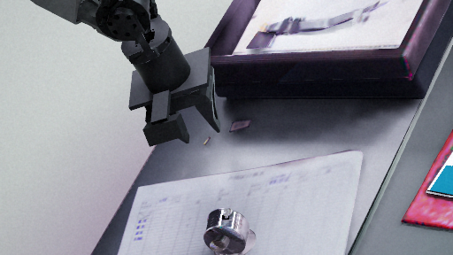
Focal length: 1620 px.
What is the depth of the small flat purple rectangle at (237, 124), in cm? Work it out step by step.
Physical size ~ 2.9 cm
Edges: (230, 127), (252, 121)
Size in pixels = sqrt((252 - 230)**2 + (127 - 121)**2) = 23 px
Distance = focal length * physical size / size in pixels = 1620 * 2.9 / 23 = 204.3 cm
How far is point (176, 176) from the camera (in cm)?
199.4
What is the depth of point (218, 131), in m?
1.974
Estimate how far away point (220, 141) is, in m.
2.012
